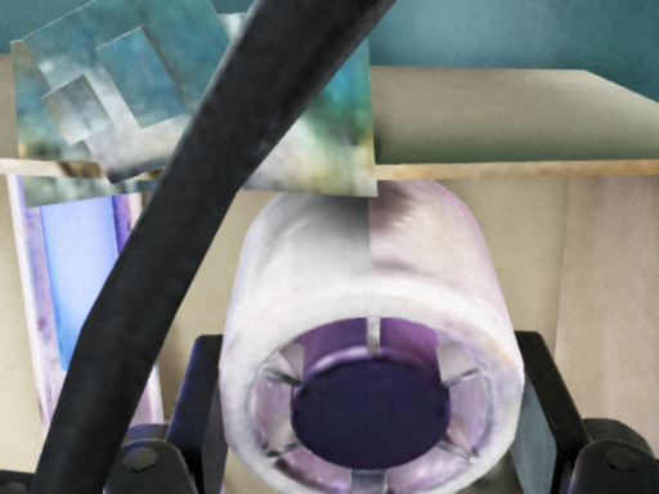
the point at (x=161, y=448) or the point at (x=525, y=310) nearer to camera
point at (x=161, y=448)
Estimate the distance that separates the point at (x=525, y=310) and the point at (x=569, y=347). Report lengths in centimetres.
1.7
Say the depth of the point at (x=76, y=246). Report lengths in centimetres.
20.3
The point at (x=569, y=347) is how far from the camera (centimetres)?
23.8
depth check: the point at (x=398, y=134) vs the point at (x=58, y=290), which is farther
point at (x=58, y=290)
